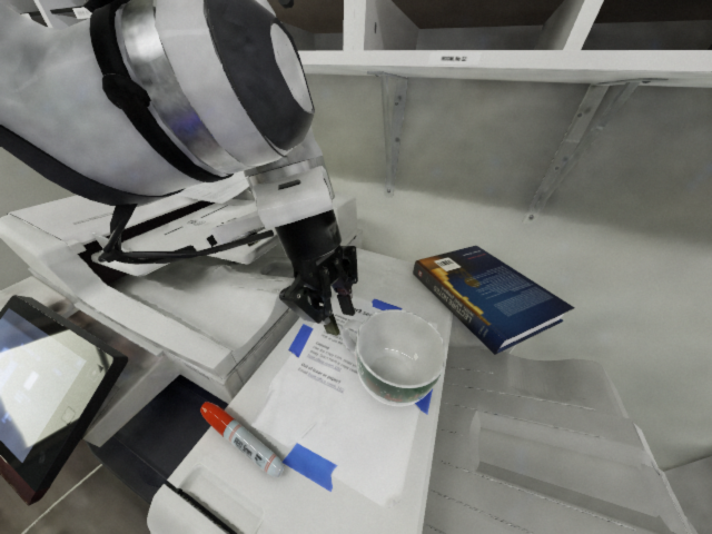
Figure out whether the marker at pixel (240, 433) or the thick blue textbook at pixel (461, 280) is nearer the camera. marker
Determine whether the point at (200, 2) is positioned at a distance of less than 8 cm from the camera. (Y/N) N
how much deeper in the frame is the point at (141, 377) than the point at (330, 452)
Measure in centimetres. 7.8
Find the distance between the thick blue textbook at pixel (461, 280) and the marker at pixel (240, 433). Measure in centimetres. 45.7
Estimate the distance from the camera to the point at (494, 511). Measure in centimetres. 29.8
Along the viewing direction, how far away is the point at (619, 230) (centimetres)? 55.4
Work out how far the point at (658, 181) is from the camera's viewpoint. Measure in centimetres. 48.5
